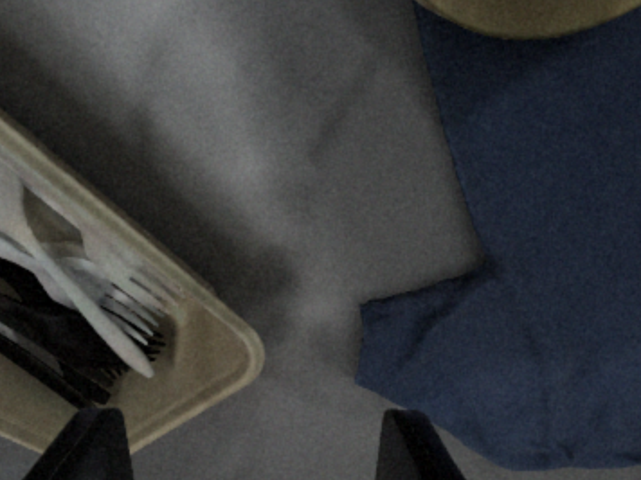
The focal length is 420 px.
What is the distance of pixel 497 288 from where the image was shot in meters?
0.21

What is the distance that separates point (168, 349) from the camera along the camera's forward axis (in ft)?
0.69

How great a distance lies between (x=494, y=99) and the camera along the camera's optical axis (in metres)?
0.18

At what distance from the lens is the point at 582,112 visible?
0.592ft

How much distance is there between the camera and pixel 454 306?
8.16 inches

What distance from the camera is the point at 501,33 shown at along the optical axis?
142 millimetres

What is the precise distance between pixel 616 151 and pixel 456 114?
0.215 feet

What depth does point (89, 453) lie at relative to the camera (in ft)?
0.17

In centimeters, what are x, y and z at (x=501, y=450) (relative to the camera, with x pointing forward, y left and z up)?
(28.3, -12.6, -15.7)

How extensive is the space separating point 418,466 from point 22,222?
178 millimetres

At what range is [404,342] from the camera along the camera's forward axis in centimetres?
22.2

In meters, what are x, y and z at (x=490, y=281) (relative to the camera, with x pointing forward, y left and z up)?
(0.205, -0.076, -0.027)

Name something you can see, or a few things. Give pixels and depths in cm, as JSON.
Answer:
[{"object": "black plastic fork", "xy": [54, 331], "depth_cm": 17.3}]
